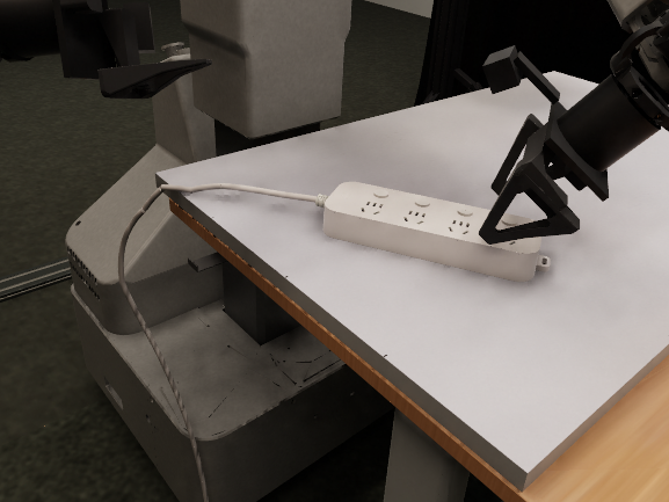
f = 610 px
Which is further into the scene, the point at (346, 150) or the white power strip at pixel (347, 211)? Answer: The point at (346, 150) is farther.
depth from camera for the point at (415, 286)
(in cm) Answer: Roughly 53 cm.
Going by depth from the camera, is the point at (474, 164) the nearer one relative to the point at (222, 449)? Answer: yes
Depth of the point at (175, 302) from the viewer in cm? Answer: It's 108 cm away.
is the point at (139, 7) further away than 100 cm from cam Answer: no
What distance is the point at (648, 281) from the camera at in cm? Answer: Around 55 cm.
